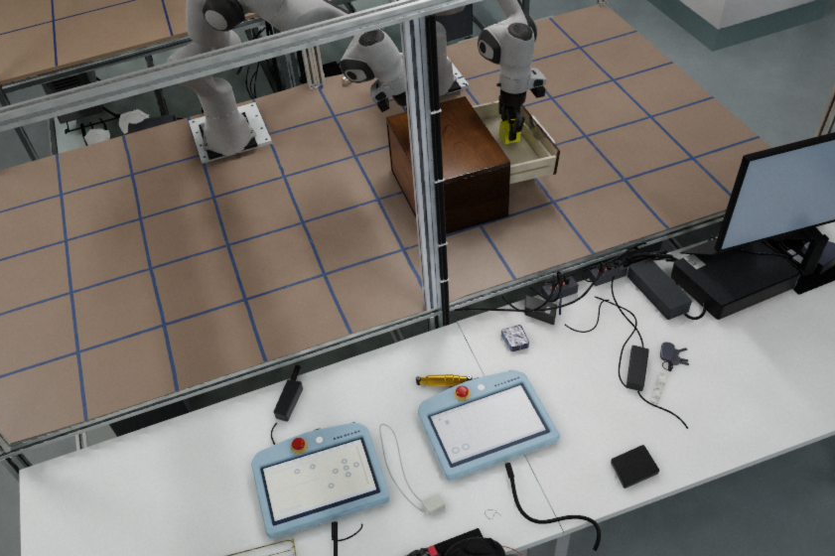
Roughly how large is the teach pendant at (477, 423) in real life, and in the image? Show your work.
True size ≈ 30.1 cm
Endpoints: (429, 441), (541, 401)
Size in the image = sqrt((541 - 429)^2 + (441 - 401)^2) = 119 px
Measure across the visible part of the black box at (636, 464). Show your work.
True size ≈ 9.5 cm
Endpoints: (616, 474), (652, 458)
Size in the image = sqrt((652 - 616)^2 + (474 - 458)^2) = 39 px
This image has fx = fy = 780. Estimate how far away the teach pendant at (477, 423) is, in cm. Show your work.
Depth = focal length * true size / size in the image = 780 * 30.1 / 119 = 197.3 cm
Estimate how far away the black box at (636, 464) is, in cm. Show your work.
Depth = focal length * true size / size in the image = 780 * 9.5 / 39 = 190.0 cm
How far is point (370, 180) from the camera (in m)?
2.530
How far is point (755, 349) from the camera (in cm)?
204.8
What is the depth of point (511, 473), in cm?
185.6
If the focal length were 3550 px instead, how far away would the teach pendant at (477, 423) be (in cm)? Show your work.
Depth = focal length * true size / size in the image = 3550 * 30.1 / 119 = 897.9 cm
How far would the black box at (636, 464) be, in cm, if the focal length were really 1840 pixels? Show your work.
Depth = focal length * true size / size in the image = 1840 * 9.5 / 39 = 448.2 cm
